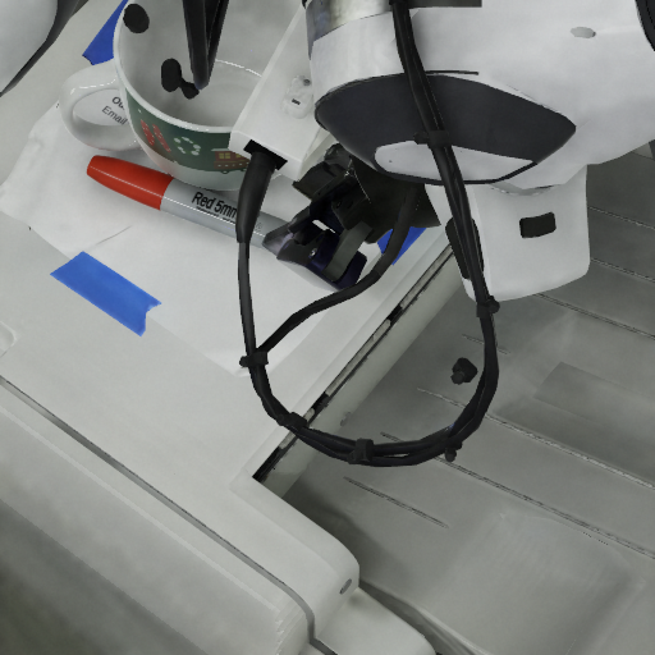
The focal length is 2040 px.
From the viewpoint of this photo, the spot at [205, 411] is 1130 mm away.
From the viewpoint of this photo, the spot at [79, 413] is 1129 mm away.
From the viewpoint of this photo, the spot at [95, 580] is 1163 mm away.
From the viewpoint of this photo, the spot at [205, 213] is 1170 mm away.
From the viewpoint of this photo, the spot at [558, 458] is 1168 mm away.
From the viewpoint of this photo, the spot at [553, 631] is 1107 mm away.
